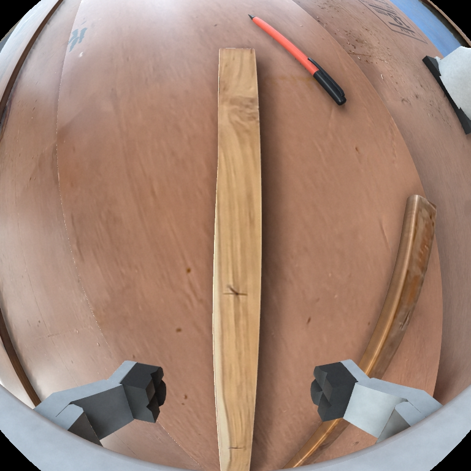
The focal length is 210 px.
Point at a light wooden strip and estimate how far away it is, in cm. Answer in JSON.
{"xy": [240, 114], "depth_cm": 12.3}
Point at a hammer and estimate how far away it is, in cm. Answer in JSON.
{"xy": [389, 335], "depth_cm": 11.4}
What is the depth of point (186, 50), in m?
0.135
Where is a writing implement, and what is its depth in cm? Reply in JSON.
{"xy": [317, 70], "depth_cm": 12.8}
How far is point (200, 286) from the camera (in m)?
0.131
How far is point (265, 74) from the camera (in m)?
0.136
